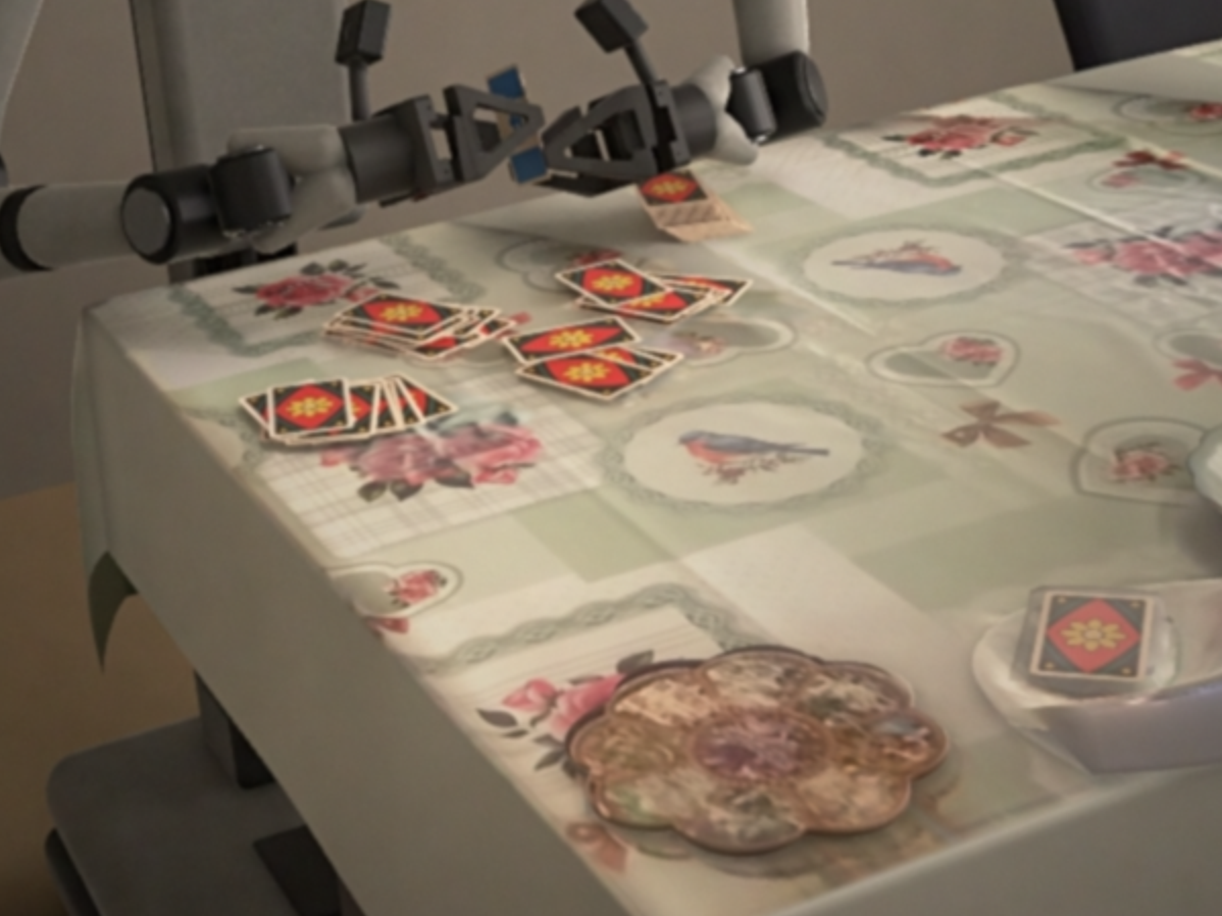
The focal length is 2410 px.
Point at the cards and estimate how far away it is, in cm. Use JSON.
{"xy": [633, 368], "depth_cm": 160.2}
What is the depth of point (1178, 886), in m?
1.121
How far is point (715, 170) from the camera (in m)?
2.008
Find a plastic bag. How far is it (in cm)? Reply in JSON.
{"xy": [1094, 662], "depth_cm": 116.8}
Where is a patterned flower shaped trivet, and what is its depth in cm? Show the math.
Pixel: (702, 776)
Edge pixels: (587, 780), (932, 718)
Apparent span = √((932 − 587)² + (780 − 718)²) = 351 px
Actual span ≈ 16.8 cm
Distance = focal length × actual span ÷ apparent span = 2410 × 16.8 ÷ 351 = 115.4 cm
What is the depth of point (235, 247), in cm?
205.6
